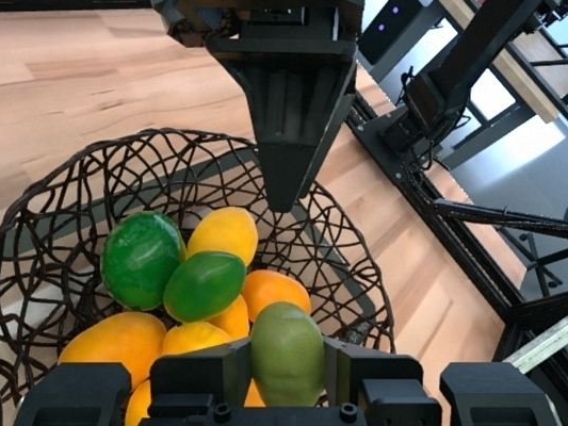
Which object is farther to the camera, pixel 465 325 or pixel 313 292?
pixel 465 325

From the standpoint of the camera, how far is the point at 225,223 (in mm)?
333

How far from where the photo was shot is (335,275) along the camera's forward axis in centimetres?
46.5

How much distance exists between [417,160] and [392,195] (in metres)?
0.072

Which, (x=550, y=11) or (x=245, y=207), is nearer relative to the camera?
(x=245, y=207)

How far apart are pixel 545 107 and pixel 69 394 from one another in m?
1.718

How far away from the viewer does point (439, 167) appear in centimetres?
74.1

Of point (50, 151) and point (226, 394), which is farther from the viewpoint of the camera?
point (50, 151)

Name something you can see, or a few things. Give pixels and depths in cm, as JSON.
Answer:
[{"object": "dull green fruit", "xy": [275, 341], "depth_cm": 17.6}, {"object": "dark green fruit", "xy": [211, 281], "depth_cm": 26.1}]

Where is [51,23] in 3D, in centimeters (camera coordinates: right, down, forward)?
(-28.3, -23.0, 43.2)

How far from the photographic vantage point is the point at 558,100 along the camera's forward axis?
4.672 feet

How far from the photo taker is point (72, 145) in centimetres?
37.5

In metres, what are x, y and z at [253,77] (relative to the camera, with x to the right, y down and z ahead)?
(-0.013, -0.057, 0.147)

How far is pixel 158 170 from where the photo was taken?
411 mm

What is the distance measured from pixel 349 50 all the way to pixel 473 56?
0.387 meters

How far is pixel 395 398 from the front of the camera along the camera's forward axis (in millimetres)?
121

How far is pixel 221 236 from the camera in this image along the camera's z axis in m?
0.323

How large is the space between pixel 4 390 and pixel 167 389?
13.7cm
